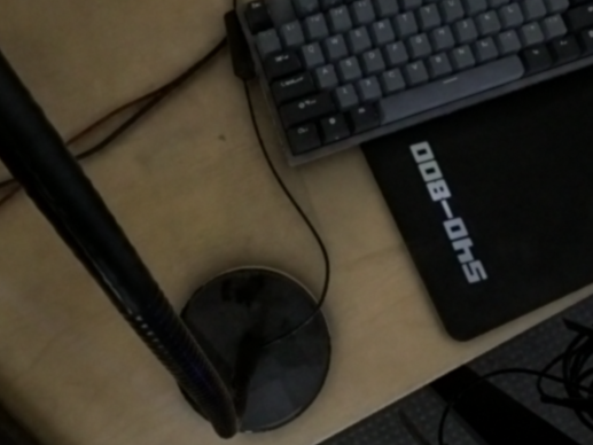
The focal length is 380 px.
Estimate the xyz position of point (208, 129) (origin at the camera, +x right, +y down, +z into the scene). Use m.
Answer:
(-0.074, -0.081, 0.311)

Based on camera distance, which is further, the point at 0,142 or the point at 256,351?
the point at 256,351

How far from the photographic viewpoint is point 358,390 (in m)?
0.307

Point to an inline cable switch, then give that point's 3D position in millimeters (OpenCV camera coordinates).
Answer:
(236, 46), at (-47, -141, 288)

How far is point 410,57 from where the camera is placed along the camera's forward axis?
0.949 ft

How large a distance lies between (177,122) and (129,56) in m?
0.071

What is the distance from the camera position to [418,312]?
31.1 cm

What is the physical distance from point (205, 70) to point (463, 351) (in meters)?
0.313

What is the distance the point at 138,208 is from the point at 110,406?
156 mm

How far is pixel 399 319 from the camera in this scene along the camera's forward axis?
31.0 cm

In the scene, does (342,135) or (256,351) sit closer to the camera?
(256,351)

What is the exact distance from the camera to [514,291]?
308 millimetres

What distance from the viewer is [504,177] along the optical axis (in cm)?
31.2

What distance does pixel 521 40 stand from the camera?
290 millimetres

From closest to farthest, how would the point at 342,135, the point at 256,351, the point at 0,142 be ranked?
1. the point at 0,142
2. the point at 256,351
3. the point at 342,135

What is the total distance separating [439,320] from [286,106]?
8.24 inches

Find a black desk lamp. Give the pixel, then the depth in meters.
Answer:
[9, 111], 0.043 meters

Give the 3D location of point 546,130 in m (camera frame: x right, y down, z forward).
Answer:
(0.208, -0.079, 0.314)

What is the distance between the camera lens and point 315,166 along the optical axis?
0.312 metres
